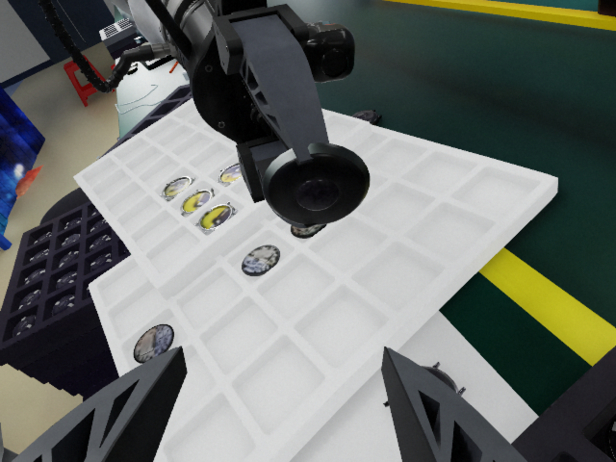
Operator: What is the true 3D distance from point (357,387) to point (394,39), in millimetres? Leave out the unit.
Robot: 846
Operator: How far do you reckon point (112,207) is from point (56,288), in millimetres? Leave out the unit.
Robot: 261
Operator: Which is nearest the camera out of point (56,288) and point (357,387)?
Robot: point (357,387)
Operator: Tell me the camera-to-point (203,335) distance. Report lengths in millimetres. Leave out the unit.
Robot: 437
